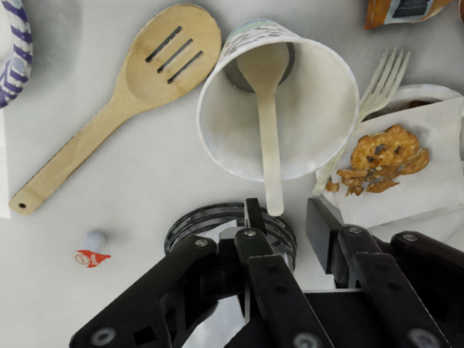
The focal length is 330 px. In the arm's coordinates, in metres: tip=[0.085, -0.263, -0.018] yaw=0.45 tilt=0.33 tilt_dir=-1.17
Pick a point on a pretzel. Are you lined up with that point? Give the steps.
Pretzel: at (357, 162)
Spot straight below the gripper: (273, 170)
Error right in the image ≈ 0.095 m
Error up in the image ≈ -0.058 m, after correcting for the viewing angle (in raw pixels, the point is above the landing spot)
Image right, in the arm's axes = (cos(yaw), sin(yaw)) = (cos(0.45), sin(0.45)) = (0.900, 0.435)
Image up, in the arm's axes = (-sin(yaw), cos(yaw)) = (-0.435, 0.900)
Move = error right × image right + error up × image up = 0.095 × (0.900, 0.435) + (-0.058) × (-0.435, 0.900) = (0.111, -0.011) m
Target = tip + move = (0.085, -0.263) + (0.111, -0.011) = (0.196, -0.274) m
Distance to move = √(0.111² + (-0.011)²) = 0.112 m
Lined up (within 0.02 m)? 0.112 ≥ 0.02, so no
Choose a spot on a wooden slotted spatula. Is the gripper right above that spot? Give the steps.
Wooden slotted spatula: at (138, 88)
Spot straight below the gripper: (273, 170)
Error right in the image ≈ -0.105 m
Error up in the image ≈ 0.013 m
Image right, in the arm's axes = (cos(yaw), sin(yaw)) = (cos(0.45), sin(0.45)) = (0.900, 0.435)
Image up, in the arm's axes = (-sin(yaw), cos(yaw)) = (-0.435, 0.900)
Move = error right × image right + error up × image up = -0.105 × (0.900, 0.435) + 0.013 × (-0.435, 0.900) = (-0.100, -0.034) m
Target = tip + move = (0.085, -0.263) + (-0.100, -0.034) = (-0.015, -0.297) m
Distance to move = √((-0.100)² + (-0.034)²) = 0.106 m
Lined up (within 0.02 m)? 0.106 ≥ 0.02, so no
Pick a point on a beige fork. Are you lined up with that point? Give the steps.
Beige fork: at (375, 104)
Spot straight below the gripper: (273, 170)
Error right in the image ≈ 0.093 m
Error up in the image ≈ 0.006 m
Image right, in the arm's axes = (cos(yaw), sin(yaw)) = (cos(0.45), sin(0.45)) = (0.900, 0.435)
Image up, in the arm's axes = (-sin(yaw), cos(yaw)) = (-0.435, 0.900)
Move = error right × image right + error up × image up = 0.093 × (0.900, 0.435) + 0.006 × (-0.435, 0.900) = (0.081, 0.046) m
Target = tip + move = (0.085, -0.263) + (0.081, 0.046) = (0.166, -0.217) m
Distance to move = √(0.081² + 0.046²) = 0.093 m
Lined up (within 0.02 m)? 0.093 ≥ 0.02, so no
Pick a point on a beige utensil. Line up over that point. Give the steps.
Beige utensil: at (253, 64)
Spot straight below the gripper: (273, 170)
Error right in the image ≈ -0.009 m
Error up in the image ≈ 0.037 m
Image right, in the arm's axes = (cos(yaw), sin(yaw)) = (cos(0.45), sin(0.45)) = (0.900, 0.435)
Image up, in the arm's axes = (-sin(yaw), cos(yaw)) = (-0.435, 0.900)
Move = error right × image right + error up × image up = -0.009 × (0.900, 0.435) + 0.037 × (-0.435, 0.900) = (-0.024, 0.029) m
Target = tip + move = (0.085, -0.263) + (-0.024, 0.029) = (0.061, -0.234) m
Distance to move = √((-0.024)² + 0.029²) = 0.038 m
Lined up already (within 0.02 m)? 0.038 ≥ 0.02, so no
